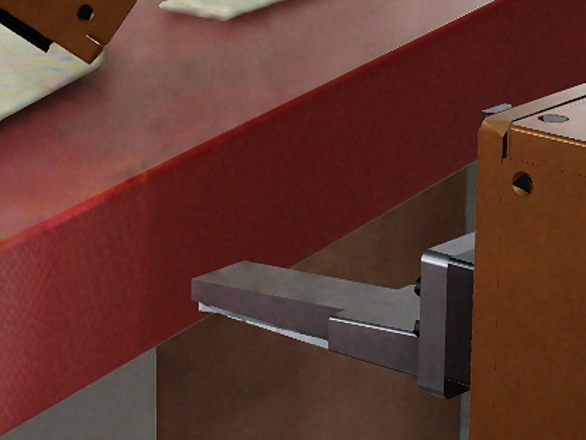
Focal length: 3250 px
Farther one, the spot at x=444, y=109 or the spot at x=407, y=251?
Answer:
the spot at x=407, y=251
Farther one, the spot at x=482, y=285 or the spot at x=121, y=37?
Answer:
the spot at x=121, y=37
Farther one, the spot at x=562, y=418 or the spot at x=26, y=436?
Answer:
the spot at x=26, y=436
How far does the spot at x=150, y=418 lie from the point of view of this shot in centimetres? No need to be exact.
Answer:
168 cm
